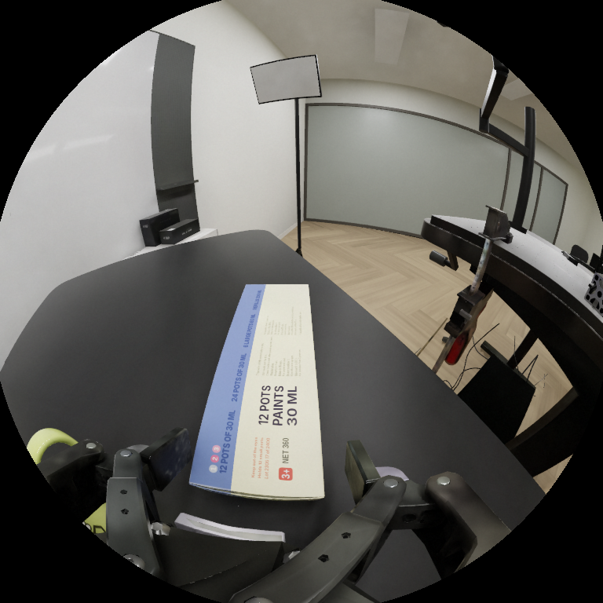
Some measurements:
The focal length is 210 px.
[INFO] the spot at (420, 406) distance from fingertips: 5 inches
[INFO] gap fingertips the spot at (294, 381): 2 inches
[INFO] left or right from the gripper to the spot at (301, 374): right
